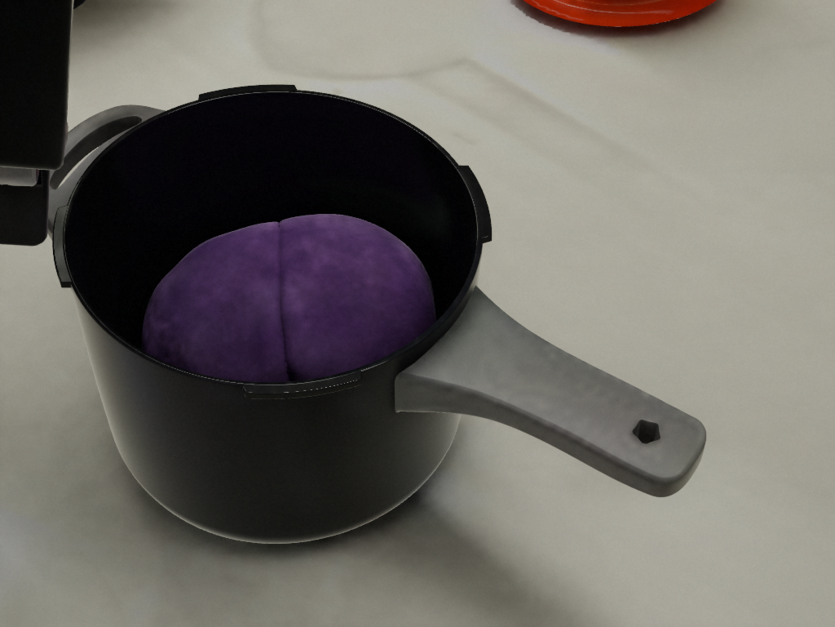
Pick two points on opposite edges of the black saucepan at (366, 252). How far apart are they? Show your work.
True size ~ 12.0 cm
Endpoints: (347, 98), (398, 505)
Size in the image = sqrt((398 - 347)**2 + (505 - 98)**2) = 410 px
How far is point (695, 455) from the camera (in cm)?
36.6
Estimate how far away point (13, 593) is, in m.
0.42
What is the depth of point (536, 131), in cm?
56.7
